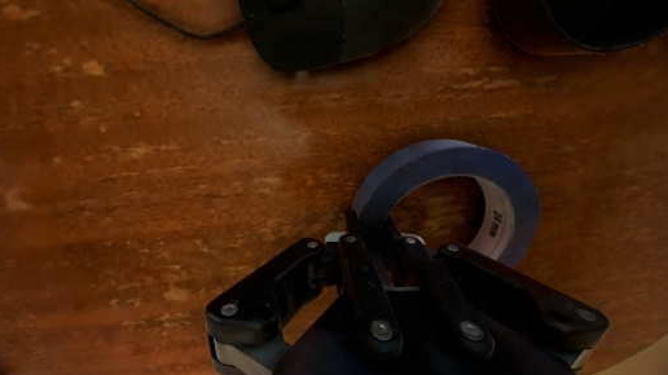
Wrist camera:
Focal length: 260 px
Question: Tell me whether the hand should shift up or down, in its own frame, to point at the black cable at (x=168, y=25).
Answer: up

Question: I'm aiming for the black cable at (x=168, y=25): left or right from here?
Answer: left

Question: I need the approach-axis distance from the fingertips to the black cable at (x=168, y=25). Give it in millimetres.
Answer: 15

